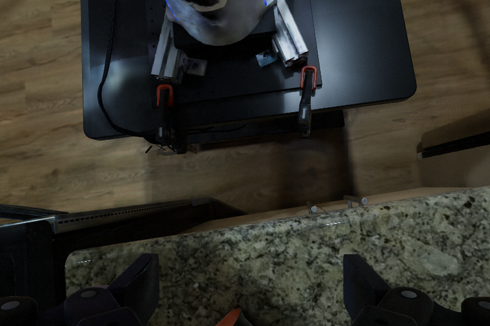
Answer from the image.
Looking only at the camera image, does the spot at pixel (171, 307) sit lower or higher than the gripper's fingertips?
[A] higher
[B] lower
[B] lower
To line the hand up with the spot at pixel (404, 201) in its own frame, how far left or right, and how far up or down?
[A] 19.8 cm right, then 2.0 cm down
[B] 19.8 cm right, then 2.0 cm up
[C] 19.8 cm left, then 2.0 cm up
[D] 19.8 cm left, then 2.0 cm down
[A] 19.8 cm right, then 2.0 cm down
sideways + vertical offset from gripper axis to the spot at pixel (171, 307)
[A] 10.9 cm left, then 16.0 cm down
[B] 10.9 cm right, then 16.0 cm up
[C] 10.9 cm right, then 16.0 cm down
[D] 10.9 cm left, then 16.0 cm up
[A] 10.9 cm left, then 16.0 cm down
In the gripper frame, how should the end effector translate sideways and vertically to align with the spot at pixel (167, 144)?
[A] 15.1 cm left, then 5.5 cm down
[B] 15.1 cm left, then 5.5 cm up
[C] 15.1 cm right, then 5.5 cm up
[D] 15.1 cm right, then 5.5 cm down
[B] 15.1 cm left, then 5.5 cm up
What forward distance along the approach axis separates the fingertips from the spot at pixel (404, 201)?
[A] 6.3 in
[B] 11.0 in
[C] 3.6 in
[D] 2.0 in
[B] 11.0 in
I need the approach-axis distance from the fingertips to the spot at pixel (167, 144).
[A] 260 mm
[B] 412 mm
[B] 412 mm
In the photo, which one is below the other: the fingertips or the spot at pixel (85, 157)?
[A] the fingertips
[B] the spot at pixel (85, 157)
[A] the fingertips
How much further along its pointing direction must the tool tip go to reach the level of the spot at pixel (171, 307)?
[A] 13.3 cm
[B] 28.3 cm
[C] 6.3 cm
[B] 28.3 cm
